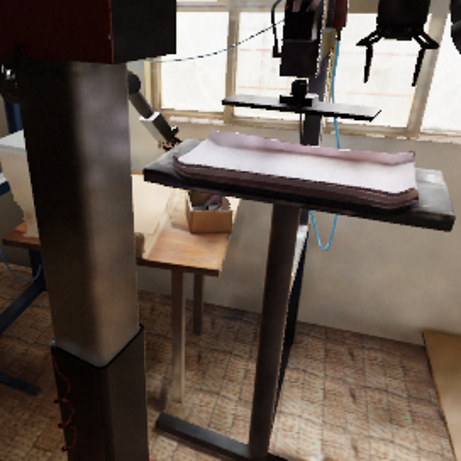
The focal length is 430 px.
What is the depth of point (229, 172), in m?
0.992
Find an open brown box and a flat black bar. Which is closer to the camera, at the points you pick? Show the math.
Open brown box: at (219, 217), depth ≈ 140.6 cm
Flat black bar: at (290, 102), depth ≈ 98.1 cm
Compare the depths: 98.1 < 140.6
Closer to the camera: flat black bar
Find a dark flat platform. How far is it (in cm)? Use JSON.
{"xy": [429, 207], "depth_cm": 85.6}
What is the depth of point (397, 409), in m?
1.672
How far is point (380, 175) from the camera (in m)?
1.022
